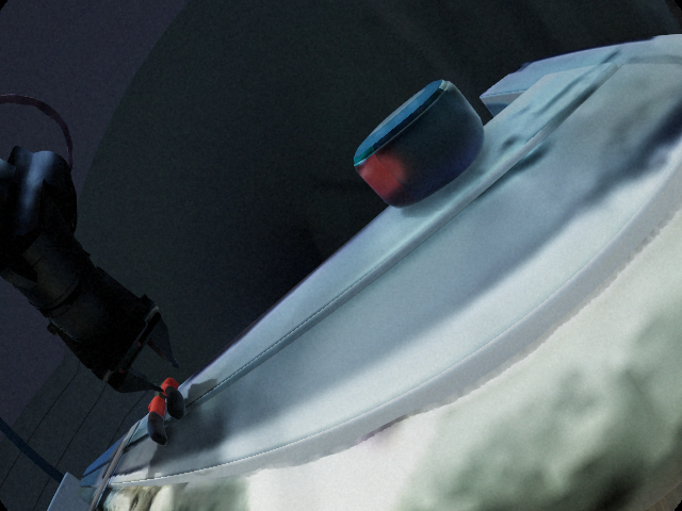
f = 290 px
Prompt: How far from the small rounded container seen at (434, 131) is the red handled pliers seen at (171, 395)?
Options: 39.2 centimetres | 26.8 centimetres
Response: 26.8 centimetres

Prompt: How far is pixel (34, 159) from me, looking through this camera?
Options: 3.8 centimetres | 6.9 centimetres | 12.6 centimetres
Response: 12.6 centimetres

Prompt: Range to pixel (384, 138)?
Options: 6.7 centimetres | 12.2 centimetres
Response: 12.2 centimetres

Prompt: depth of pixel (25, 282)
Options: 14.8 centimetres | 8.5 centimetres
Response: 8.5 centimetres

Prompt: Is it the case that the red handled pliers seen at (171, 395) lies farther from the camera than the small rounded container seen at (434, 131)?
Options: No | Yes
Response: Yes

